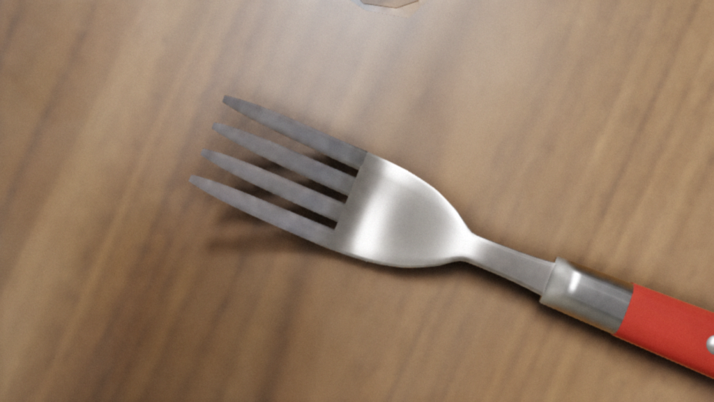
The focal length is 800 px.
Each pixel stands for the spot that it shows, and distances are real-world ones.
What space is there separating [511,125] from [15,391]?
0.14m

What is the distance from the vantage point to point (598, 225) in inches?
7.48

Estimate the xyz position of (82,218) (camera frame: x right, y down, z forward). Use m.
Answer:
(-0.068, 0.004, 0.197)

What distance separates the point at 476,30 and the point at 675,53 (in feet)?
0.16

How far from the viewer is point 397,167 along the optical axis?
19.1 cm

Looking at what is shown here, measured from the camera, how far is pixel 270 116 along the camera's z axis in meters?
0.18

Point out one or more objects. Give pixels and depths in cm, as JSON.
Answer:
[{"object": "fork", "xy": [395, 206], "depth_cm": 19.0}]

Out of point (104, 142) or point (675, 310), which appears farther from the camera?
point (104, 142)

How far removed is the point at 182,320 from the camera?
0.19m

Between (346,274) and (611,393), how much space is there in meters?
0.07

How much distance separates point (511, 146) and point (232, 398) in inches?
3.55

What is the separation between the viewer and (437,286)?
0.627 feet

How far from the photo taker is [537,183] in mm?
192

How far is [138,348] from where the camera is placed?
0.19 metres

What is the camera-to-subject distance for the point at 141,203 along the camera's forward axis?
197mm

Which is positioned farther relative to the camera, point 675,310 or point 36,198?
point 36,198

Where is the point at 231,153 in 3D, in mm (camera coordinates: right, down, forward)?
(-31, -12, 196)
